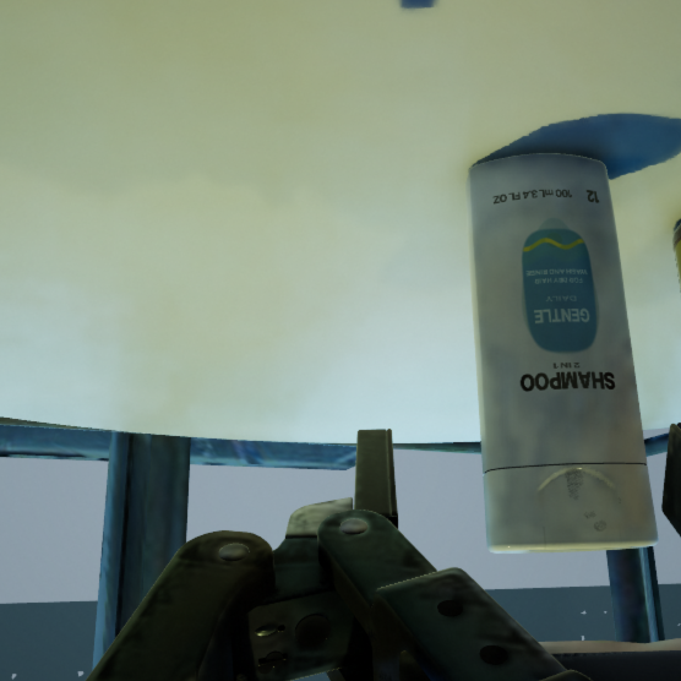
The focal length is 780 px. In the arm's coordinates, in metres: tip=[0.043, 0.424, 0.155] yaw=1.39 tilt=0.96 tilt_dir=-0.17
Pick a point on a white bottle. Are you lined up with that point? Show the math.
White bottle: pixel (534, 271)
Spot straight below the gripper: (489, 62)
Error right in the picture: about 0.017 m
Error up in the picture: about -0.043 m
Picture right, in the arm's axes = (cos(yaw), sin(yaw)) = (cos(1.39), sin(1.39)) = (0.180, 0.984)
Picture up, in the arm's axes = (-sin(yaw), cos(yaw)) = (-0.984, 0.180)
Move = error right * picture right + error up * picture up = 0.017 * (0.180, 0.984) + (-0.043) * (-0.984, 0.180) = (0.045, 0.009) m
Target = tip + move = (0.043, 0.424) + (0.045, 0.009) = (0.088, 0.433) m
Length of the move = sqrt(0.045^2 + 0.009^2) = 0.046 m
Lined up (within 0.02 m)? 0.046 >= 0.02, so no
